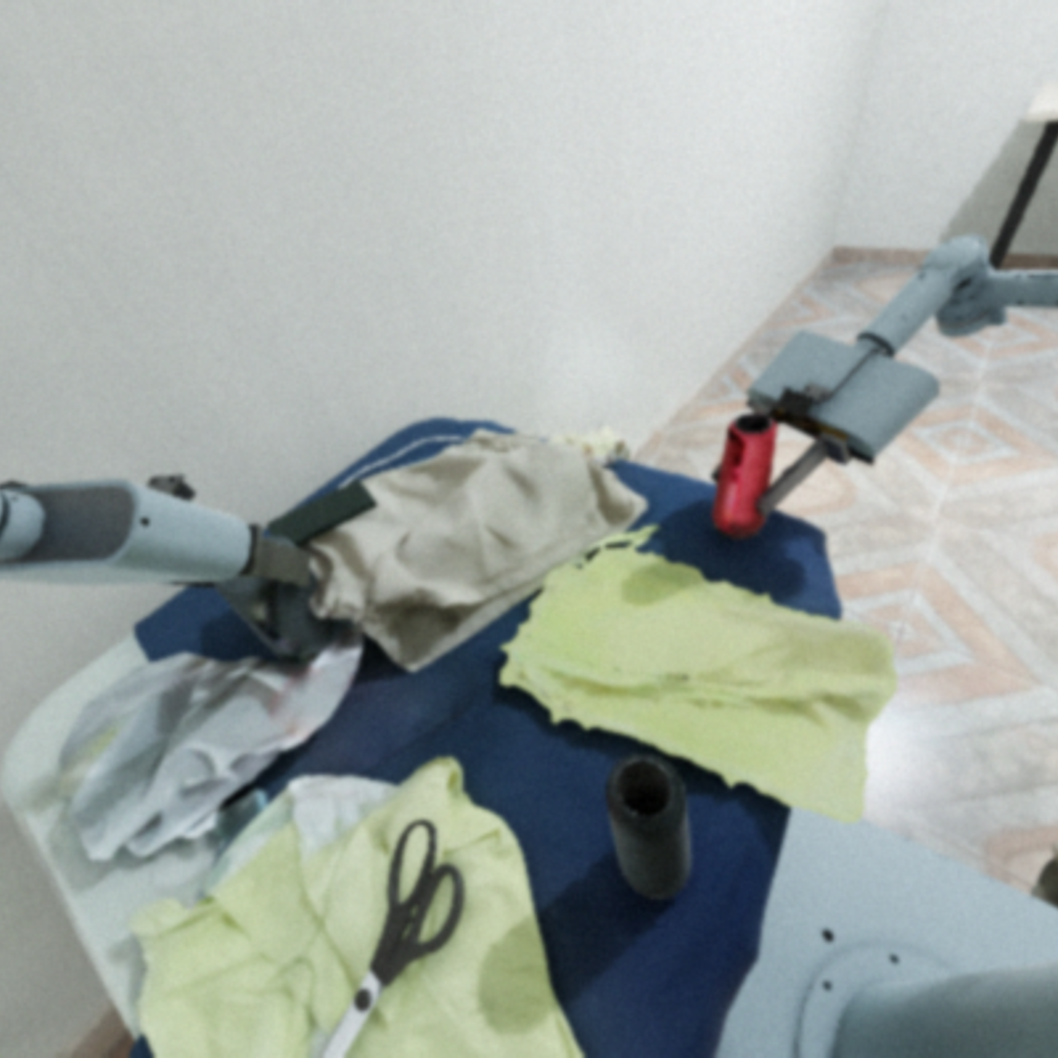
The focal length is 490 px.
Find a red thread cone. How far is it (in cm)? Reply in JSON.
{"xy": [760, 435], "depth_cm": 46.9}
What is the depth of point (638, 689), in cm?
44.9
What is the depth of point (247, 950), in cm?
35.4
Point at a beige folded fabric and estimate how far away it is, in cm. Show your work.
Location: (503, 527)
Endpoints: (329, 616), (581, 449)
Size in pixels = √((581 - 329)² + (616 - 449)²) = 302 px
Real size ≈ 33.4 cm
Distance = focal length · real size / size in pixels = 490 · 33.4 / 302 = 54.2 cm
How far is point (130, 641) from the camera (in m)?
0.605
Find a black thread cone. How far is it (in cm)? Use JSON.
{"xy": [657, 797], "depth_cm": 33.9}
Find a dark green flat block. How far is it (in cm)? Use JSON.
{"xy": [355, 503], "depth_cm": 56.7}
